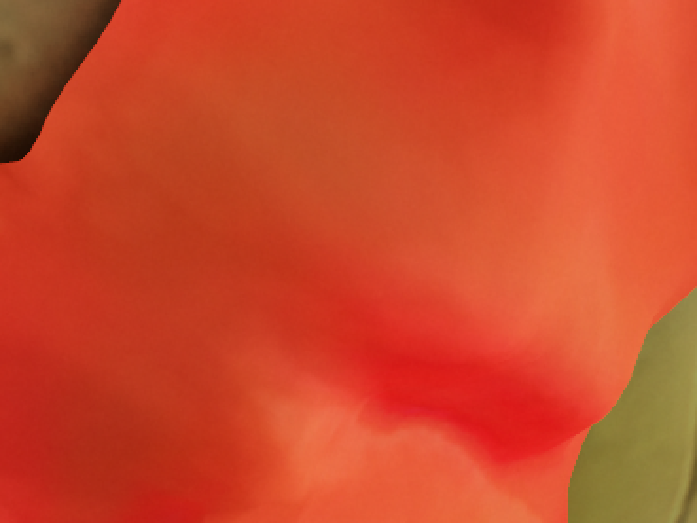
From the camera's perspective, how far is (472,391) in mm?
163

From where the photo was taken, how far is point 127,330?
139mm

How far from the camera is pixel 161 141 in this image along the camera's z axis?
13.8cm

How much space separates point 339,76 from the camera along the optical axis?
5.51 inches

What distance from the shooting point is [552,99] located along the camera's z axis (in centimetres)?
14.5

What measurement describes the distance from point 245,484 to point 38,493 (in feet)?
0.088

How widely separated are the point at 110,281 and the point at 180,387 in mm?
15

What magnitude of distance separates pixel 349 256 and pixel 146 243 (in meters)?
0.024

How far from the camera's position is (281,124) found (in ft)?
0.454

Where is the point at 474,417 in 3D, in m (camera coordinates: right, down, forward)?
(0.019, 0.023, 0.174)

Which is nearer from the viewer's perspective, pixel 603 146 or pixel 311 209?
pixel 311 209

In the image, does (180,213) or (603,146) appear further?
(603,146)

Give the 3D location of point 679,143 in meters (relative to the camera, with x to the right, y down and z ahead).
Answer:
(0.048, -0.017, 0.179)

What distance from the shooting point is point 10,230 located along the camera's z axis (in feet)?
0.454

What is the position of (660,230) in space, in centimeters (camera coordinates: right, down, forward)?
(4.7, -0.5, 18.3)

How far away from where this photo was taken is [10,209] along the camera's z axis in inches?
5.44

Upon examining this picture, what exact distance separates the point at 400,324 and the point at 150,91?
0.040m

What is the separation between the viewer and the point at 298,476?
145 millimetres
